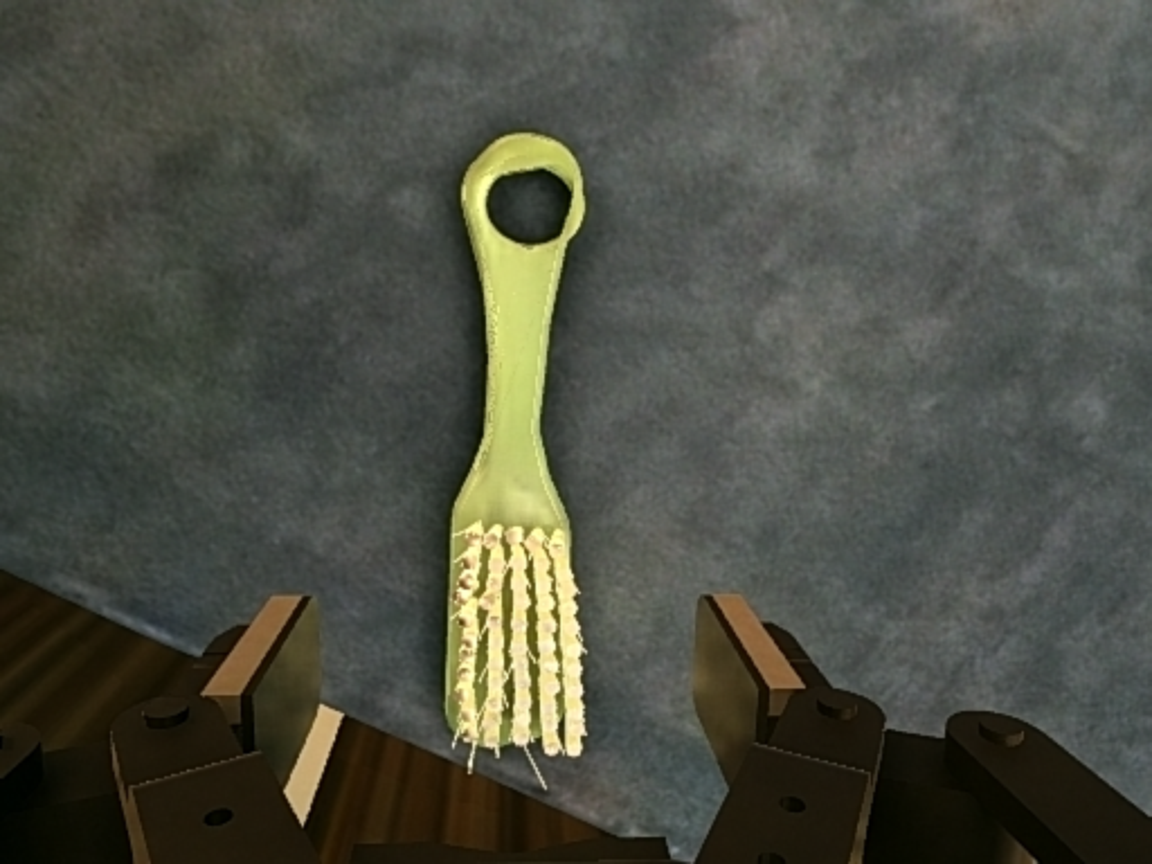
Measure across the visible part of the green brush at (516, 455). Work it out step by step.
True size ~ 15.4 cm
Opposite edges: (516, 133), (516, 744)
Size in the image = 744 - 133 = 611 px
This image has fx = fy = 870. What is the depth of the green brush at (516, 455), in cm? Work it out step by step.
Distance from the camera = focal length * true size / size in the image = 870 * 15.4 / 611 = 21.9 cm
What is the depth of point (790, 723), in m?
0.106
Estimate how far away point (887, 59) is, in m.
0.215
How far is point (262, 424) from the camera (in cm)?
22.2
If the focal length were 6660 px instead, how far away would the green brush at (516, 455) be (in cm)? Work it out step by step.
Distance from the camera = focal length * true size / size in the image = 6660 * 15.4 / 611 = 167.9 cm
